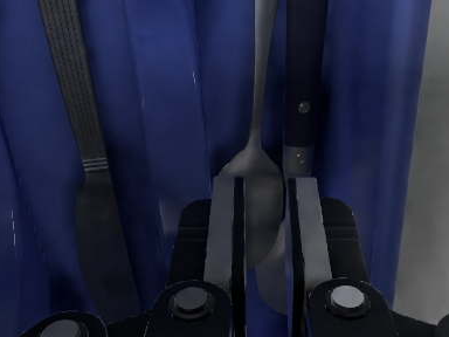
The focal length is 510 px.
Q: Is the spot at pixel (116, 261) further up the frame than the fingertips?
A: no
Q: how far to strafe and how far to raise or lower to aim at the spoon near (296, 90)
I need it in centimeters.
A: 1.2 cm right, 0.6 cm up
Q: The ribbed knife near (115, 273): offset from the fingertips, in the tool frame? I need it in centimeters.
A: 6.0 cm left, 7.0 cm down, 6.0 cm forward
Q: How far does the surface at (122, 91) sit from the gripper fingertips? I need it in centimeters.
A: 8.3 cm
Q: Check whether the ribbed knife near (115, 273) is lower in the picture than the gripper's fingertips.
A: yes
